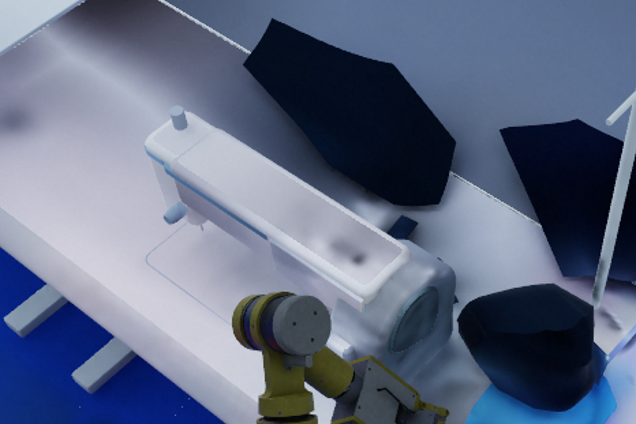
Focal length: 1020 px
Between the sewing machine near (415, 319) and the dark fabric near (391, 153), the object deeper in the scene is the dark fabric.
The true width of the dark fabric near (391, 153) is 0.19 meters.
